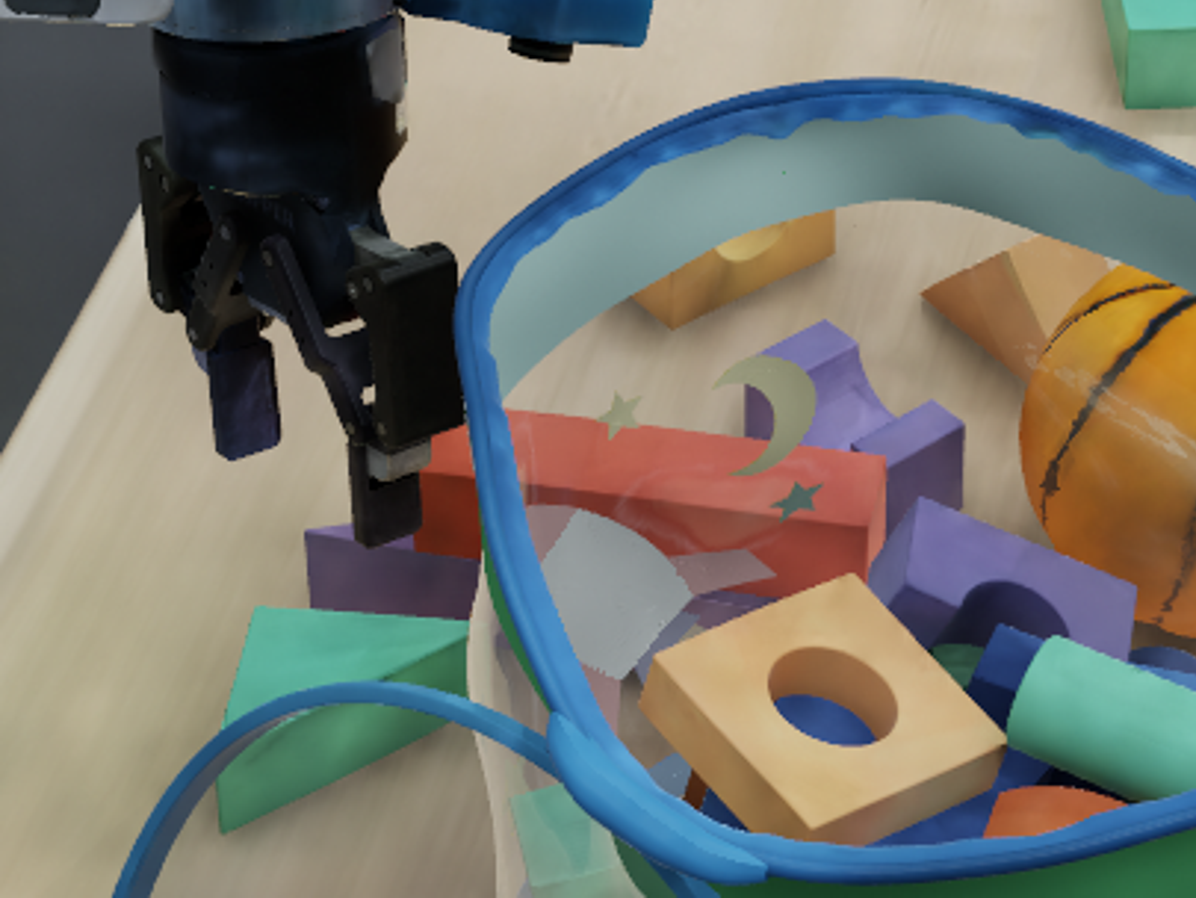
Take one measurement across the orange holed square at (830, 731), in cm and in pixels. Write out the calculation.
True size: about 7.9 cm
Edge pixels: (729, 622), (915, 823)
Size in pixels = sqrt((915 - 729)^2 + (823 - 622)^2) = 274 px
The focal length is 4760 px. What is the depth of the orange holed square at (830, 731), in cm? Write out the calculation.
Depth = focal length * true size / size in pixels = 4760 * 7.9 / 274 = 137.2 cm
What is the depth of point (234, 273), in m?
1.473
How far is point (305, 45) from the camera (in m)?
1.405
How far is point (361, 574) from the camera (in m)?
1.580
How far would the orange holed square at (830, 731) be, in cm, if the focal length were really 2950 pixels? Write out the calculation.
Depth = focal length * true size / size in pixels = 2950 * 7.9 / 274 = 85.1 cm
